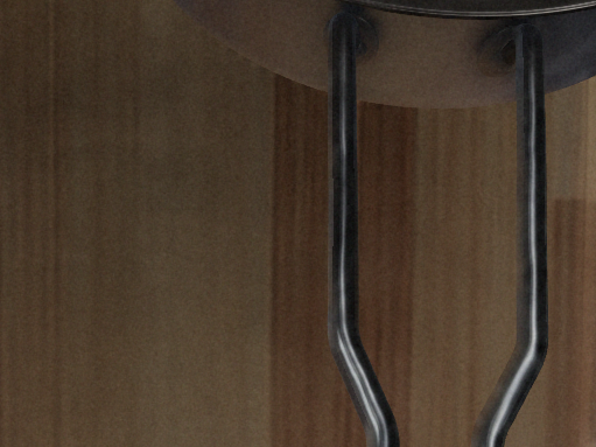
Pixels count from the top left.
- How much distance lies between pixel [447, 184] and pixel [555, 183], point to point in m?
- 0.024 m
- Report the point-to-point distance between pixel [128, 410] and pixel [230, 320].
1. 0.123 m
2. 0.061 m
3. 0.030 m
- 3.
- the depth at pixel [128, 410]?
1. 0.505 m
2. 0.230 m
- 2.
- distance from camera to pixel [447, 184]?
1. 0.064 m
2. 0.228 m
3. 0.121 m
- 2.
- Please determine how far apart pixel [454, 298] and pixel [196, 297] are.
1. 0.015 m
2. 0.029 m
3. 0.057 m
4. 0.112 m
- 3.
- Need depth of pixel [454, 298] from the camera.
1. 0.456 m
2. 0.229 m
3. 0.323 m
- 2.
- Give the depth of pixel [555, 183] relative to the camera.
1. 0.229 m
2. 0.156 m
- 1.
